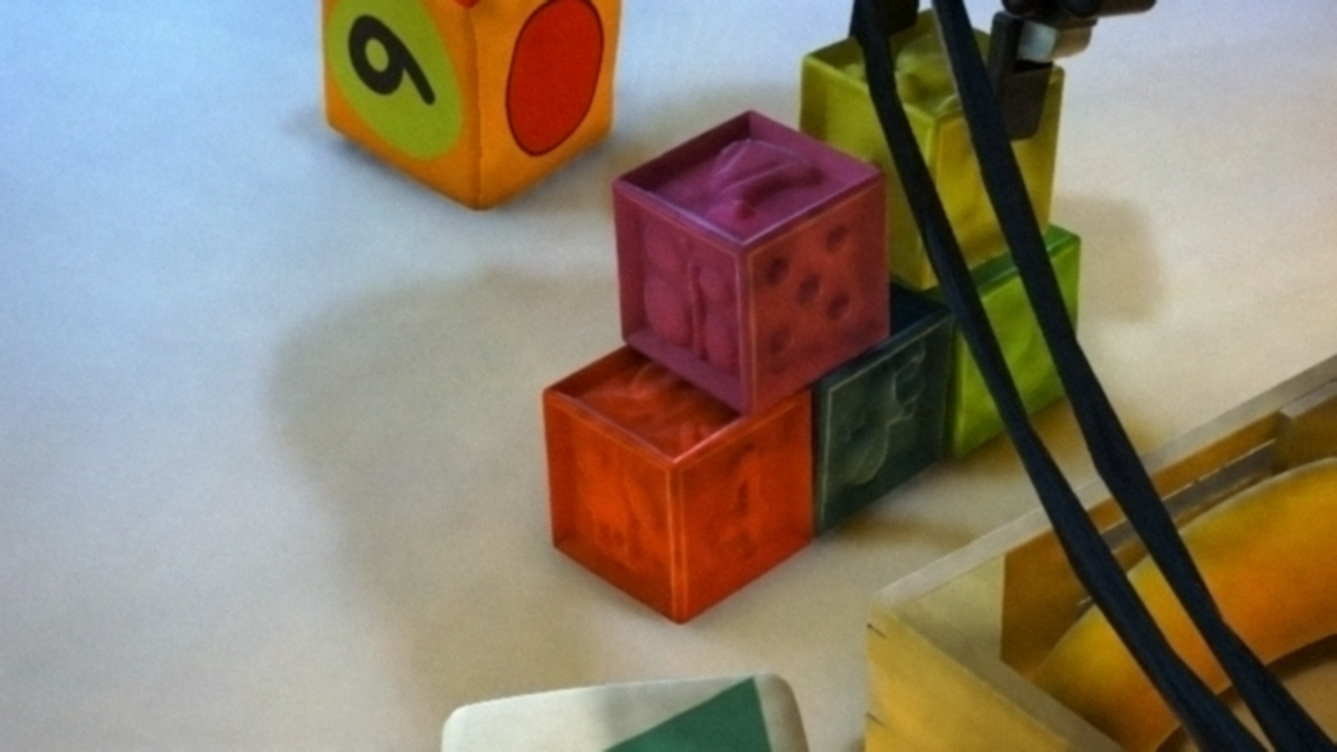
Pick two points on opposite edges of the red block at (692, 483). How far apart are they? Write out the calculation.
Real size: about 7.4 cm
Edges: (548, 486), (810, 482)
Apparent size = sqrt((810 - 548)^2 + (486 - 482)^2) = 262 px
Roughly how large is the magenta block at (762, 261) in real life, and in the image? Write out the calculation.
Real size: about 7.4 cm
Edges: (618, 272), (887, 253)
Apparent size = sqrt((887 - 618)^2 + (272 - 253)^2) = 270 px
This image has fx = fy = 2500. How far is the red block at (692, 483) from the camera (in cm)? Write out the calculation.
Distance from the camera = focal length * real size / apparent size = 2500 * 7.4 / 262 = 70.6 cm
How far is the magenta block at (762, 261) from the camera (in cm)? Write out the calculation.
Distance from the camera = focal length * real size / apparent size = 2500 * 7.4 / 270 = 68.5 cm
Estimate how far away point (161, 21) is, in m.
1.024
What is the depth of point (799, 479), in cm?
69.9
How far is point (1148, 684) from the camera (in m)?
0.603
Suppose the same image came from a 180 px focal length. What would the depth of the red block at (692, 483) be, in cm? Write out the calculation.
Distance from the camera = focal length * real size / apparent size = 180 * 7.4 / 262 = 5.1 cm
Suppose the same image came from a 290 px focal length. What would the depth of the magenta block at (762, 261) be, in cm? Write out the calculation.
Distance from the camera = focal length * real size / apparent size = 290 * 7.4 / 270 = 7.9 cm
